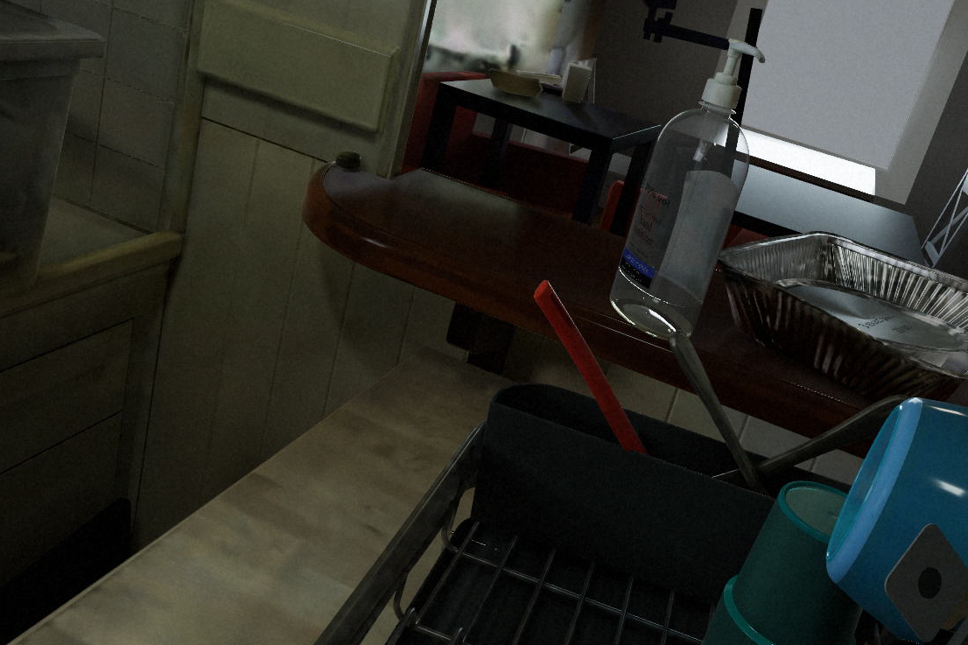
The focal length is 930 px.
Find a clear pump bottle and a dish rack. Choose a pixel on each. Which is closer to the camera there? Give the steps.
Clear pump bottle: at (668, 201), depth ≈ 81.5 cm
Dish rack: at (389, 578), depth ≈ 56.2 cm
Comparison: 56.2 < 81.5
Answer: dish rack
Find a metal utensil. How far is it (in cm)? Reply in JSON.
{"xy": [703, 385], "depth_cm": 64.3}
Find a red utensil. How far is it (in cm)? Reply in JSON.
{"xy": [566, 334], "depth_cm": 60.8}
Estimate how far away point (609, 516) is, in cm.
65.9
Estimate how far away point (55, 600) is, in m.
1.17
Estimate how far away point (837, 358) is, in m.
0.84
